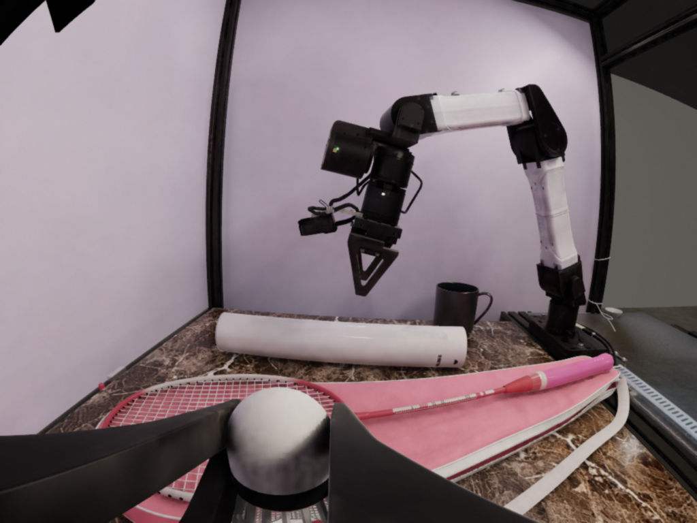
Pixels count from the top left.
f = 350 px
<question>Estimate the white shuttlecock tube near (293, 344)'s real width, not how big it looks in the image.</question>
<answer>2.5 inches</answer>
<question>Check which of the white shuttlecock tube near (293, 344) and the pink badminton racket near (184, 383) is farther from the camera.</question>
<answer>the white shuttlecock tube</answer>
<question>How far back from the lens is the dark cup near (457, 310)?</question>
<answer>25.7 inches</answer>
